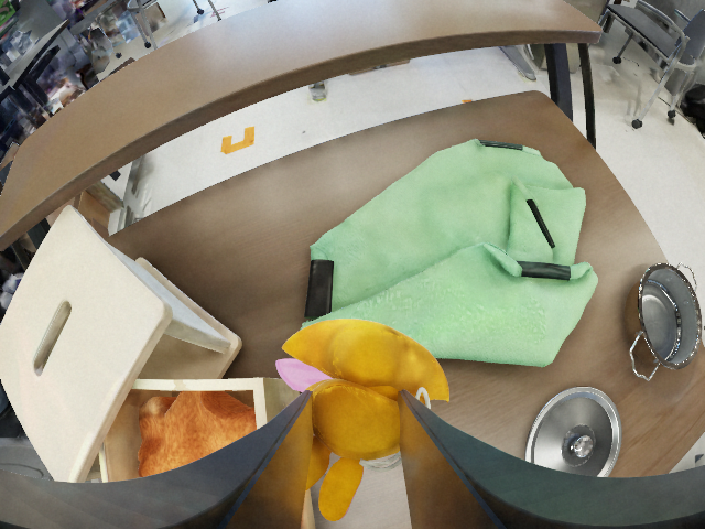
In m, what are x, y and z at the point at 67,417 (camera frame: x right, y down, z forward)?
(-0.168, 0.090, 0.128)

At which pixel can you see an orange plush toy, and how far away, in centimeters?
[367, 409], 10.3 centimeters

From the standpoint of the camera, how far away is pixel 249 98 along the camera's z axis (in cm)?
18.8

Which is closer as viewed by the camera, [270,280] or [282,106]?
[270,280]

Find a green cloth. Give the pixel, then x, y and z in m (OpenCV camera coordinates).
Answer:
(506, 267), at (0.116, 0.002, 0.230)

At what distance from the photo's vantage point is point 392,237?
10.50 inches

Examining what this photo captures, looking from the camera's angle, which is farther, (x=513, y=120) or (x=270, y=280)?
(x=513, y=120)

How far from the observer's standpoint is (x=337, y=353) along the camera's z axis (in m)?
0.111

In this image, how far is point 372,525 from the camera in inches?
7.44

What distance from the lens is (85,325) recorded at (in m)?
0.148

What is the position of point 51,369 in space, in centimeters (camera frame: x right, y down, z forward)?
(-19.0, 6.6, 13.8)

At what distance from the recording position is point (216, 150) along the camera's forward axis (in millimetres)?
1285

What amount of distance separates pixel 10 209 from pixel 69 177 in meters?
0.098

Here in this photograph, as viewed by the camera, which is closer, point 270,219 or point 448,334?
point 448,334

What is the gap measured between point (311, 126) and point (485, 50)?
1.096 metres

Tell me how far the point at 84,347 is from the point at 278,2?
0.323m

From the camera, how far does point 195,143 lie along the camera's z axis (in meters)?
1.319

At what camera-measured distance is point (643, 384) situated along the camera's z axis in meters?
0.201

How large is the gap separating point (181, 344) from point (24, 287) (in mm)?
144

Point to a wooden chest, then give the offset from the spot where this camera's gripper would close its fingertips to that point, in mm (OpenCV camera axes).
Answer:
(64, 310), offset (-190, -18, 46)

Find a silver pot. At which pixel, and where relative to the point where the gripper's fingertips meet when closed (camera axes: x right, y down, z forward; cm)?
[659,316], offset (29.9, 0.3, 10.9)
